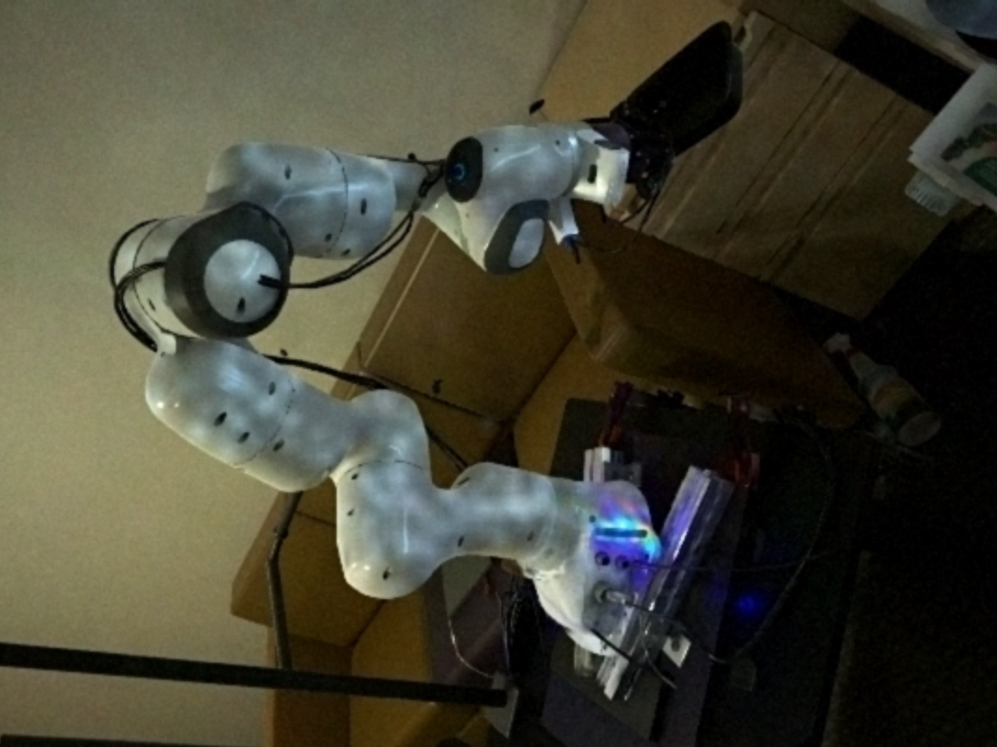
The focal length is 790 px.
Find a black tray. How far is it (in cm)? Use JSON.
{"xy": [696, 100], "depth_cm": 108.0}
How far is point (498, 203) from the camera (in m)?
0.885
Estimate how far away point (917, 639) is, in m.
1.467
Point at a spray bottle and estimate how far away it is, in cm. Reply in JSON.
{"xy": [885, 399], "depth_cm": 155.8}
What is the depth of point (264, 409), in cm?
73.1
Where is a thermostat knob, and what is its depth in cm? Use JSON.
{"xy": [947, 199], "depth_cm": 100.1}
